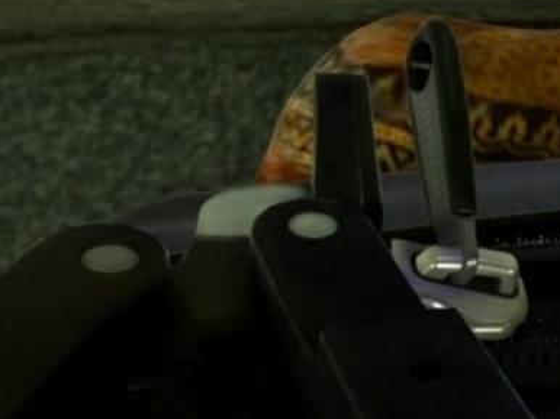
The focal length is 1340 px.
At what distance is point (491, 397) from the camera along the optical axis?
95 mm

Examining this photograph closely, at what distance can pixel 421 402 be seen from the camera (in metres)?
0.094

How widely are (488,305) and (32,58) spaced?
376 millimetres

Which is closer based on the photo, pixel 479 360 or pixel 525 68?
pixel 479 360

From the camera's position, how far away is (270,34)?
552 mm

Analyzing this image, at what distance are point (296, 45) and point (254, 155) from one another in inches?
1.93

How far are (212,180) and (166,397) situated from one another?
0.422 metres

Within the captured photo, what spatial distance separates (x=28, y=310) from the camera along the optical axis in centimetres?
11.2

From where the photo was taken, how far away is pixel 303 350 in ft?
0.356

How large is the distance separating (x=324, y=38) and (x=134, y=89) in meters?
0.081

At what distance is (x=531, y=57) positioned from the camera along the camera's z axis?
1.366 ft

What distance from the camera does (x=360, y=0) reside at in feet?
3.280

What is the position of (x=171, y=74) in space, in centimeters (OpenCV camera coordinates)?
(-4.3, -5.4, 54.1)

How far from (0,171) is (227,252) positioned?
16.26 inches

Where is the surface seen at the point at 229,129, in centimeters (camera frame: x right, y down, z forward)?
(-2.0, -3.2, 54.2)

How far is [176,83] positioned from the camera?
0.541m

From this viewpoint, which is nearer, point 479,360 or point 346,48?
point 479,360

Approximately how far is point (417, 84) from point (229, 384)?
0.091m

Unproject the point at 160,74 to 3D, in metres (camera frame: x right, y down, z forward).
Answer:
(-0.048, -0.054, 0.541)

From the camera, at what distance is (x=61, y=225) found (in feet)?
1.753
